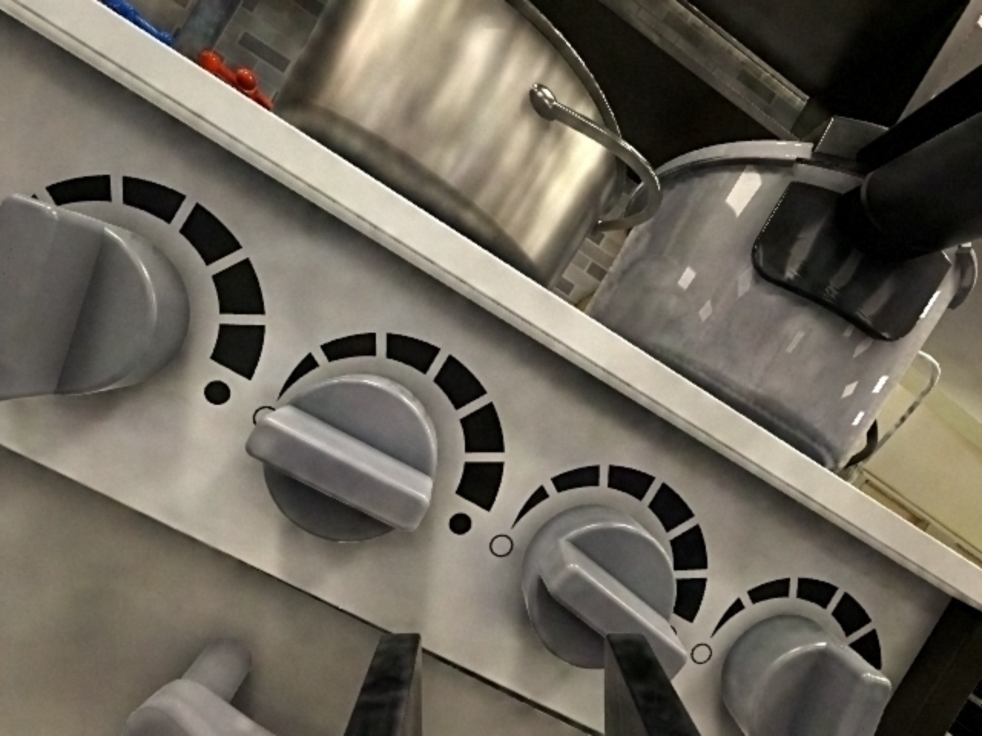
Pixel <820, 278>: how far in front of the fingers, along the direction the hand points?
4.5 cm
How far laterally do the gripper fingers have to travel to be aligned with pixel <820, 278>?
9.5 cm to the right
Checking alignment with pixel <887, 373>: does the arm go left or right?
right
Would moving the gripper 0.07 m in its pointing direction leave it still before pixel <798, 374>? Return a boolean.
false
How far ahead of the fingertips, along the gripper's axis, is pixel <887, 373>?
5.4 cm
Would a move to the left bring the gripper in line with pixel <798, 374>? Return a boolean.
false
